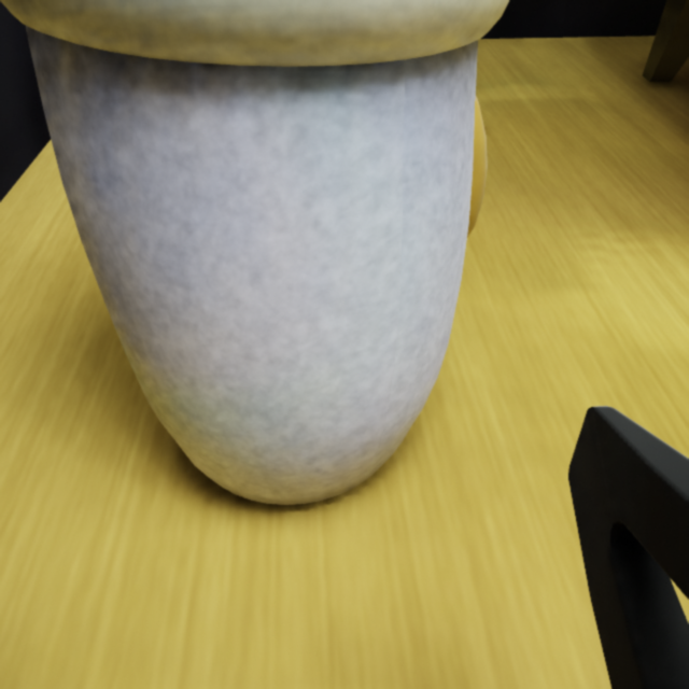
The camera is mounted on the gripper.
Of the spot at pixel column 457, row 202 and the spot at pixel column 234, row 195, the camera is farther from the spot at pixel column 457, row 202.
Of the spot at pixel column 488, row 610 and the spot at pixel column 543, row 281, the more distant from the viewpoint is the spot at pixel column 543, row 281.
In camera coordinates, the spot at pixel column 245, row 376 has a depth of 13.8 cm.
